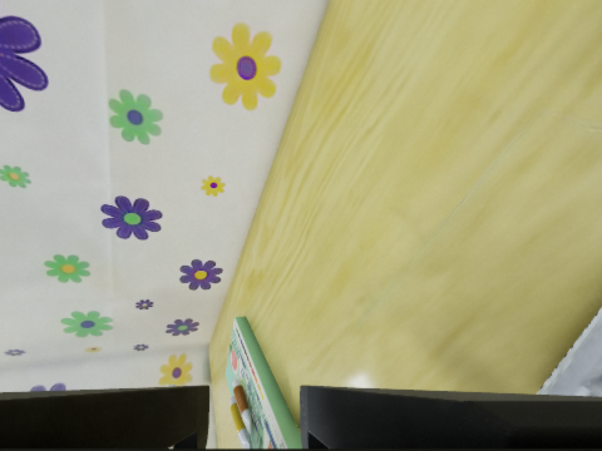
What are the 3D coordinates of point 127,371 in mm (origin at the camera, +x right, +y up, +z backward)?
(-340, -284, -479)

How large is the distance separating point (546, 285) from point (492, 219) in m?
0.029

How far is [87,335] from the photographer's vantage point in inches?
16.19

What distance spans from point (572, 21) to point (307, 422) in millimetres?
153

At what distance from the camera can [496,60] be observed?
126mm

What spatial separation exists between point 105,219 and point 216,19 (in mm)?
256

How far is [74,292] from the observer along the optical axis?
350mm

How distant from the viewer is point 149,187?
299 mm

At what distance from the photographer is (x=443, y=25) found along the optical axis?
0.147m

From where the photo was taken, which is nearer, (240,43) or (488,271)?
(488,271)

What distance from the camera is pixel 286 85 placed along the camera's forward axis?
10.88 inches

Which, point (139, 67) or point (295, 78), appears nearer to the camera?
point (139, 67)

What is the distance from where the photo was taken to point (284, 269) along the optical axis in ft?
0.922

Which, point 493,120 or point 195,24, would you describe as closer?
point 493,120

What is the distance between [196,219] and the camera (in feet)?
1.149

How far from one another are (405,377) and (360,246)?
0.252 ft

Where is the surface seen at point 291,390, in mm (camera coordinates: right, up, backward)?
(-12, -153, -252)
